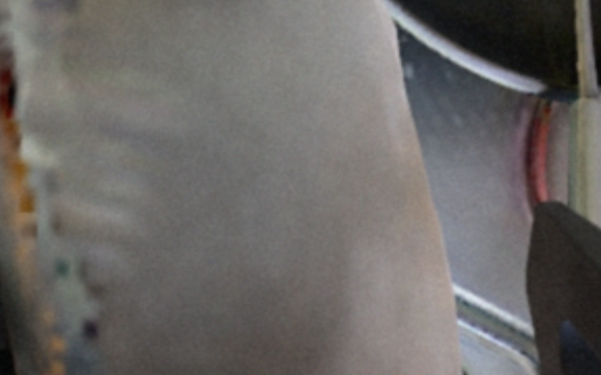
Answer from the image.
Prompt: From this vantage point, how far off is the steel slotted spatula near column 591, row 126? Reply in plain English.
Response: Looking through the camera, the steel slotted spatula near column 591, row 126 is about 12.8 inches away.

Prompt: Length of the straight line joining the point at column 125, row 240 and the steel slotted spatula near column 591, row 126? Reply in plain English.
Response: The 3D distance between the point at column 125, row 240 and the steel slotted spatula near column 591, row 126 comes to 10.4 inches.

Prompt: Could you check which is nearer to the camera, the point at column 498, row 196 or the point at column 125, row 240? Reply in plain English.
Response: Of the point at column 125, row 240 and the point at column 498, row 196, the one nearer the lens is the point at column 125, row 240.

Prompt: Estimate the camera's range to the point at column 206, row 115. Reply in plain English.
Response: The point at column 206, row 115 is at a depth of 3.5 inches.

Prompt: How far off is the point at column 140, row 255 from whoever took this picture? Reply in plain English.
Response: From the viewpoint of this photo, the point at column 140, row 255 is 3.6 inches away.

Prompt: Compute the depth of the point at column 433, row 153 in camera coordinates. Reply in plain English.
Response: The camera sees the point at column 433, row 153 at a depth of 16.9 inches.

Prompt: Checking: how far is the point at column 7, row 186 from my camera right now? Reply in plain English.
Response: The camera sees the point at column 7, row 186 at a depth of 3.9 inches.

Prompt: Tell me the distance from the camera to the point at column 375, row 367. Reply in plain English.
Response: Along the camera's viewing axis, the point at column 375, row 367 is 3.5 inches out.

